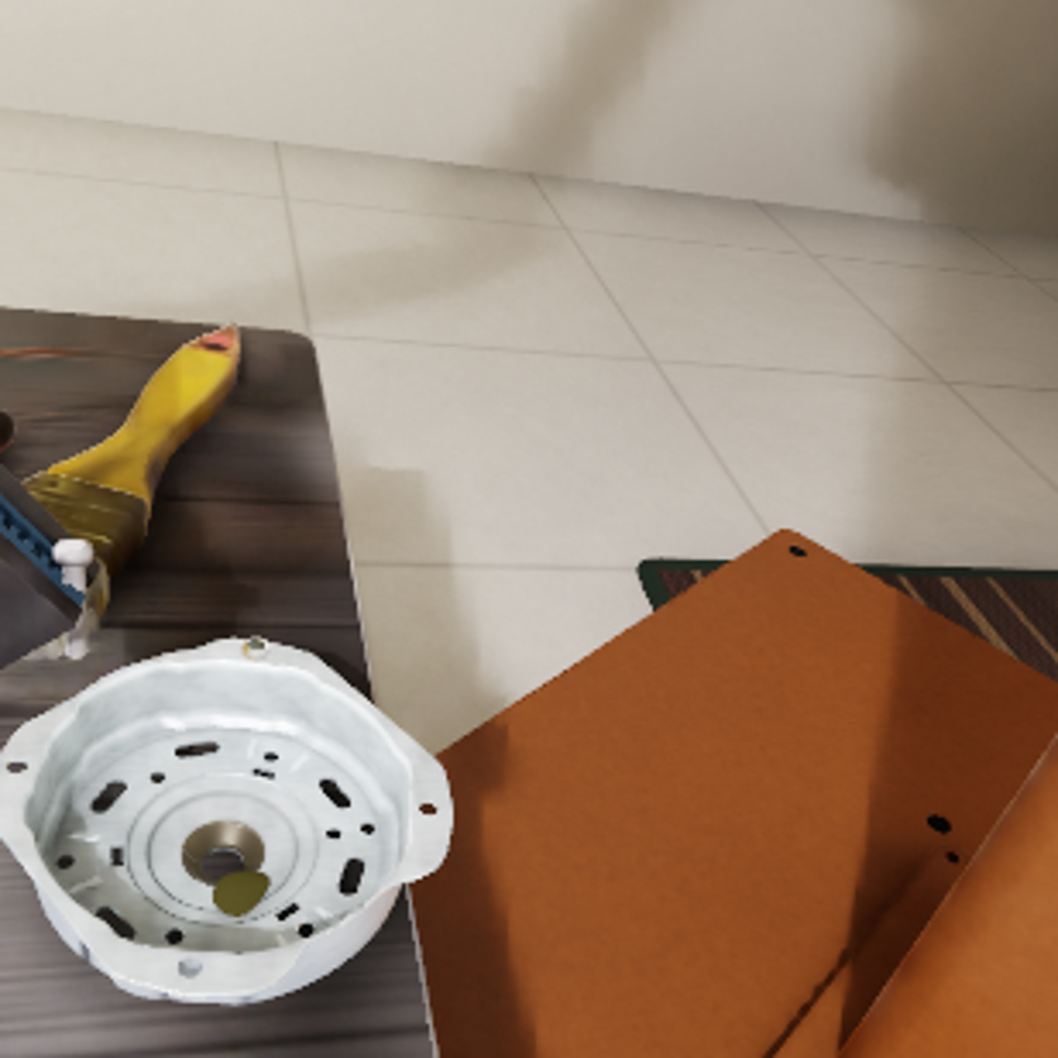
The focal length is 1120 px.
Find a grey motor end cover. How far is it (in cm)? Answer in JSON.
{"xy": [63, 750], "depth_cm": 26.4}
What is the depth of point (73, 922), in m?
0.220
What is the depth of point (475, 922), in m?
0.454
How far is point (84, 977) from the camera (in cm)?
24.3
